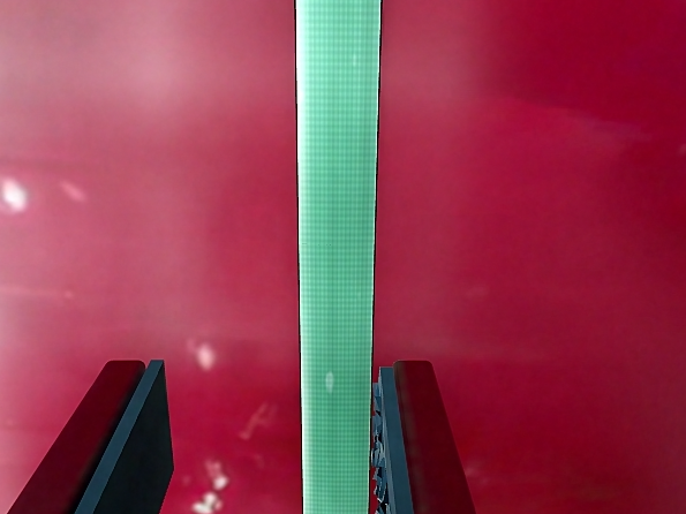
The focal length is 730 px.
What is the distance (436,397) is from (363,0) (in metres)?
0.071

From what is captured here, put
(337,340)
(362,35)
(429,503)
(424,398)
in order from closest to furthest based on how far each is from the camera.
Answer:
(429,503), (424,398), (362,35), (337,340)

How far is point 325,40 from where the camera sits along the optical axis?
0.131m

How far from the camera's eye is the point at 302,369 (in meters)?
0.156

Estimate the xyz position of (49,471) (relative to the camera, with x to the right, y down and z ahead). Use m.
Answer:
(-0.035, 0.025, 0.086)

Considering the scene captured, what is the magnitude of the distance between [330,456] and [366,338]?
3.1 centimetres

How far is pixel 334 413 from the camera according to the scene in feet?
0.523

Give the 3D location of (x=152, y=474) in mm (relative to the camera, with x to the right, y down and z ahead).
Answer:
(-27, 31, 104)

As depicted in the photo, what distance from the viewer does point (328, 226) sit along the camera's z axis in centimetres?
14.4

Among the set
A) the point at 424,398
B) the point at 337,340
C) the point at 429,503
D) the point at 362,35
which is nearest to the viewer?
the point at 429,503

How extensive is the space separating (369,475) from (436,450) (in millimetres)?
80

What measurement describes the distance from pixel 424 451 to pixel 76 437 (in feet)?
0.144

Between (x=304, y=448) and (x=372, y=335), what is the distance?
3.2cm

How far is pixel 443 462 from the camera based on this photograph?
88mm

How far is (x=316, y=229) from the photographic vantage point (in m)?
0.144

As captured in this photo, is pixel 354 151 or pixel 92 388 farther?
pixel 354 151

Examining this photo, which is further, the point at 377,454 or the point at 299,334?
the point at 299,334

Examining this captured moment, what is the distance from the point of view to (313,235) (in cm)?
14.5

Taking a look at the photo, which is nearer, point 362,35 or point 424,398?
point 424,398

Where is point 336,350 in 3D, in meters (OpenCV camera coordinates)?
(-0.001, 0.020, 0.154)

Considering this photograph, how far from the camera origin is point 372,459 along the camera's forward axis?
0.113 meters

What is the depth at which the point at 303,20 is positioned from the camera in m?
0.130
